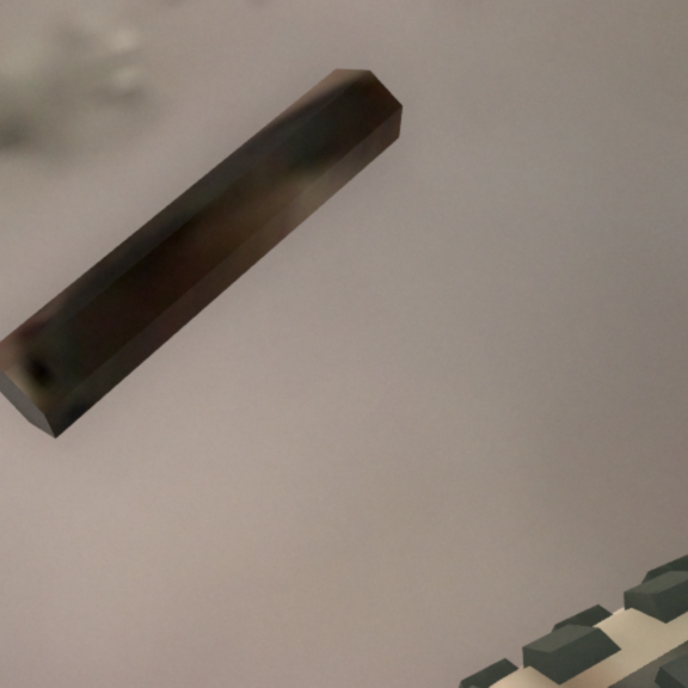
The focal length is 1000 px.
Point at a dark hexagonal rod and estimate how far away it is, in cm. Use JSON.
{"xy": [124, 326], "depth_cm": 13.6}
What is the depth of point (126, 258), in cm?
14.1
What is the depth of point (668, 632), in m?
0.08
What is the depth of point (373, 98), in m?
0.15
